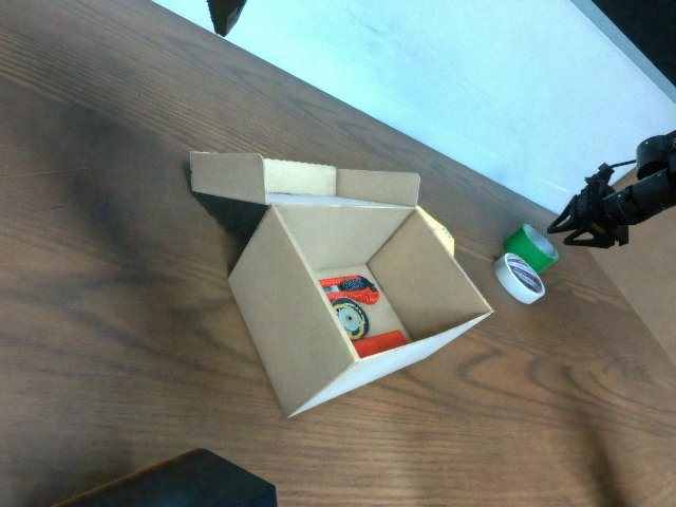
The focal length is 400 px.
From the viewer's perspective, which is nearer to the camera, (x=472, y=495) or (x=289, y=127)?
(x=472, y=495)

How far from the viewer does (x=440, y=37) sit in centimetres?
73.2

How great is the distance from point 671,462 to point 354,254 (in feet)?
1.893

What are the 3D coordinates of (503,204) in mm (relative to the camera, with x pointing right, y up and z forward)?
(389, 116, 932)

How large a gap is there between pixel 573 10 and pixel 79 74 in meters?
0.815

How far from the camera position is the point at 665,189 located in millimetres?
578

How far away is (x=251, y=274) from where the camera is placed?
12.80 inches

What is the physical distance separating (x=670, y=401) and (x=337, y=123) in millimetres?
788

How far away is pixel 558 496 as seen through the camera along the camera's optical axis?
1.340 feet

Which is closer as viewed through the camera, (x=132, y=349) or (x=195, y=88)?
(x=132, y=349)

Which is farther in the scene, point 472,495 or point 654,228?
point 654,228

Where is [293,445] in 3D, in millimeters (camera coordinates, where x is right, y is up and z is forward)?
(-33, -142, 294)

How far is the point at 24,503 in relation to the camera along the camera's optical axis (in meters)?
0.200

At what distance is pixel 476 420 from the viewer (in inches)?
16.36

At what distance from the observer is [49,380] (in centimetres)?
23.8

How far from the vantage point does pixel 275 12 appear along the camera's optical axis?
2.178 ft

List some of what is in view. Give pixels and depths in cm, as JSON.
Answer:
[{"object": "cardboard box", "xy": [278, 315], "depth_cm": 30.2}]

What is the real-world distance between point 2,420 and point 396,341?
28.7 cm
